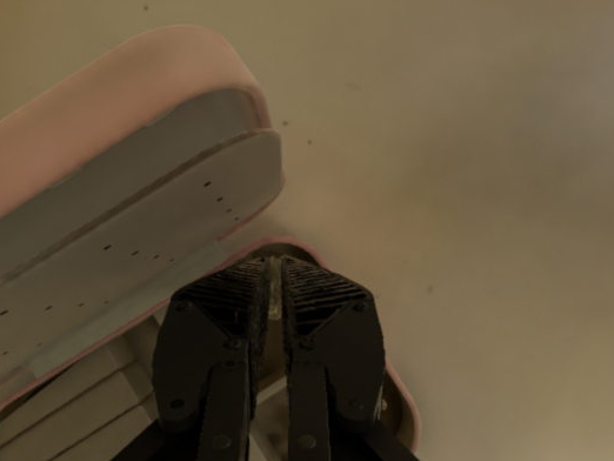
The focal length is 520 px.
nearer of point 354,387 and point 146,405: point 354,387
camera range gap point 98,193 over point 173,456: 38 millimetres
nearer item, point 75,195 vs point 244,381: point 244,381
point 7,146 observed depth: 99 millimetres
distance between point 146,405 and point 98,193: 103 millimetres
